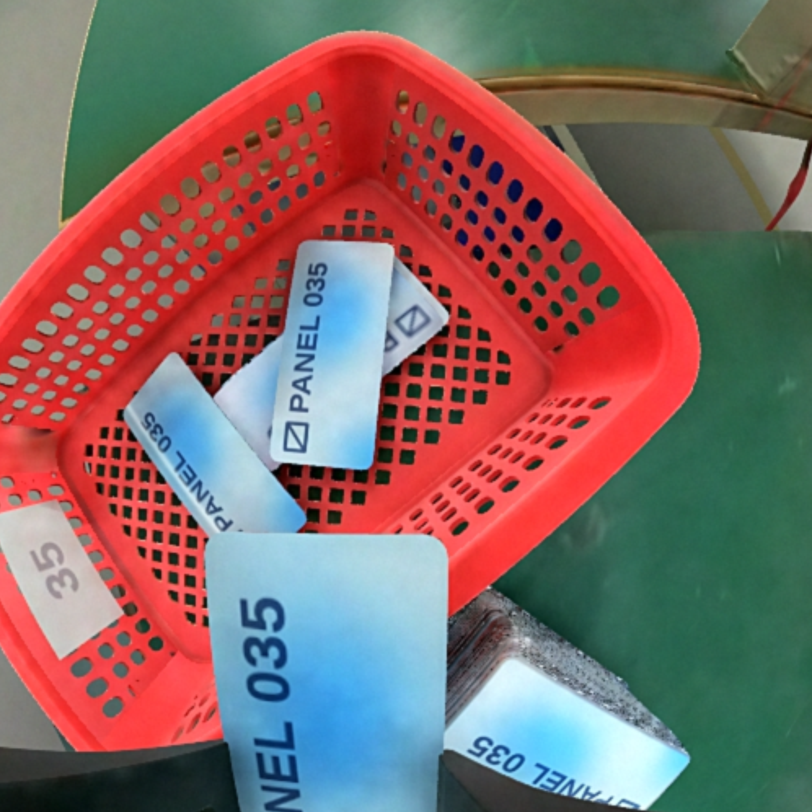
Input: How much do I need to move up or down, in my own frame, to center the gripper on the small red basket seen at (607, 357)? [centimeters]
Output: 9.2 up
Input: I need the approach-axis distance from the fingertips to the small red basket. [centimeters] Just the number.
Output: 4.8
Input: Could you work out how far sideways the hand must move to line up with the small red basket? [centimeters]
Output: 7.3 right
